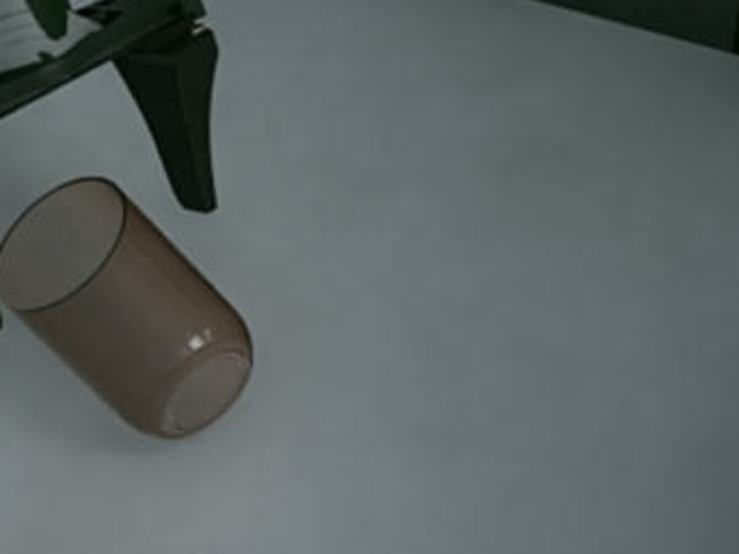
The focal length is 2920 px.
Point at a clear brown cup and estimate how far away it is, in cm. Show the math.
Position in the image: (148, 345)
Opposite edges: (24, 210), (226, 412)
Apparent size = √((226 − 24)² + (412 − 210)²) = 286 px
Actual size ≈ 11.5 cm
Depth = focal length × actual size / apparent size = 2920 × 11.5 / 286 = 117.4 cm
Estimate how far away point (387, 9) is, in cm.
133.6
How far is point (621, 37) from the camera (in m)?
1.31
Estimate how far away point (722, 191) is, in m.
1.25
